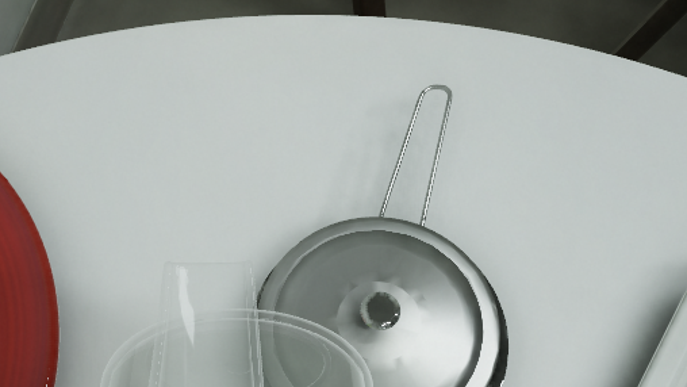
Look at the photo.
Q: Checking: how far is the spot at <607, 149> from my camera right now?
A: ~45.7 cm
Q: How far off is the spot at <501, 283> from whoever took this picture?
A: ~42.3 cm
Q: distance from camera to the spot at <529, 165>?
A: ~45.2 cm
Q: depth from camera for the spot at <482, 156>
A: ~45.4 cm
